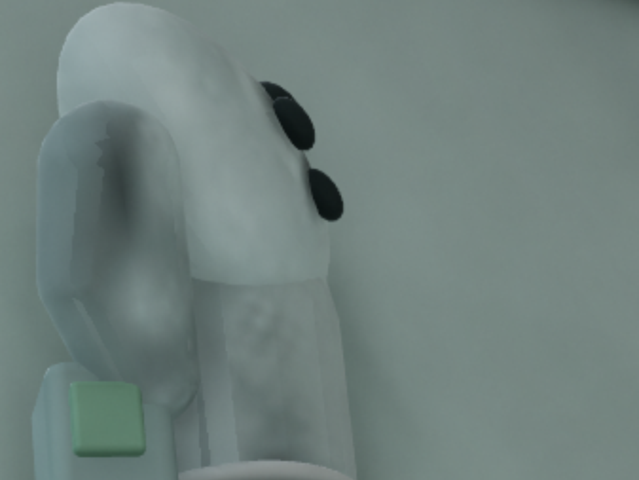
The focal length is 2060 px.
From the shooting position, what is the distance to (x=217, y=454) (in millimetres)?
289

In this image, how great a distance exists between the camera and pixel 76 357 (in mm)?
289

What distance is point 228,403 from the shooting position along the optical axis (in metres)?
0.293

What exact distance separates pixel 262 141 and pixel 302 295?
0.080 ft

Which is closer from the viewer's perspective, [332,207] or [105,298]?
[105,298]

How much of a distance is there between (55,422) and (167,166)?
3.8cm

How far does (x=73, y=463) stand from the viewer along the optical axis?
0.281 metres

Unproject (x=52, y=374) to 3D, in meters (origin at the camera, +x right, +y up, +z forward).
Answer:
(-0.037, -0.019, 0.288)

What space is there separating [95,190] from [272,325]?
3.6 cm

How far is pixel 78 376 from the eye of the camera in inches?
11.33

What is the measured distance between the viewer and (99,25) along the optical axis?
0.301 metres

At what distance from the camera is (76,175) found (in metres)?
0.283

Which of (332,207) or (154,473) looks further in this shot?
(332,207)

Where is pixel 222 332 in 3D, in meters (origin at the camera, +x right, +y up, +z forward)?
(-0.014, -0.013, 0.298)

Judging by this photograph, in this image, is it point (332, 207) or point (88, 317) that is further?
point (332, 207)

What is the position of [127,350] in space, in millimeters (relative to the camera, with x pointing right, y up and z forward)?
(-26, -15, 286)

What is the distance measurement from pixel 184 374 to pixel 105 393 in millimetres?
12

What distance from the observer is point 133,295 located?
0.285 m

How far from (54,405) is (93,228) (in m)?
0.025

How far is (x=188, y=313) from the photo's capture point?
0.954 feet
